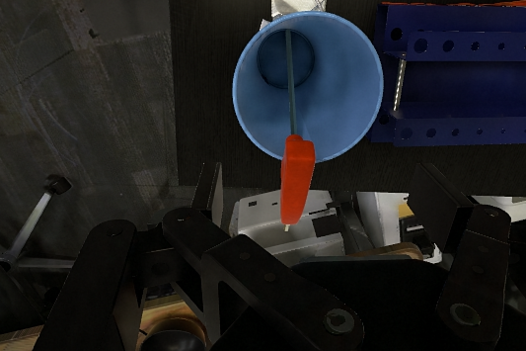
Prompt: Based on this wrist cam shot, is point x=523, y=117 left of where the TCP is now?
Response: no

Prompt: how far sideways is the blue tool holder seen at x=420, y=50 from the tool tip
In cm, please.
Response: 12.1cm right

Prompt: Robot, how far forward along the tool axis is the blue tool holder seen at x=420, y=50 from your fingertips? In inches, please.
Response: 6.3in

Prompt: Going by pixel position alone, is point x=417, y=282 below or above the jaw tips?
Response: below

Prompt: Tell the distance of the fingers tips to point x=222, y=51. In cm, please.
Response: 19.9cm

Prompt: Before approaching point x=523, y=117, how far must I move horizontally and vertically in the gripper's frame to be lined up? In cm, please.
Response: 19.7cm right, 1.0cm down

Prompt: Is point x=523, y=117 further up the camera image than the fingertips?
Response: yes

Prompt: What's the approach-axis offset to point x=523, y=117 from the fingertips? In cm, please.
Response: 11.0cm

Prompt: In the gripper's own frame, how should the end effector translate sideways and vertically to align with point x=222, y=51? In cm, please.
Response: 5.5cm left, 3.6cm up

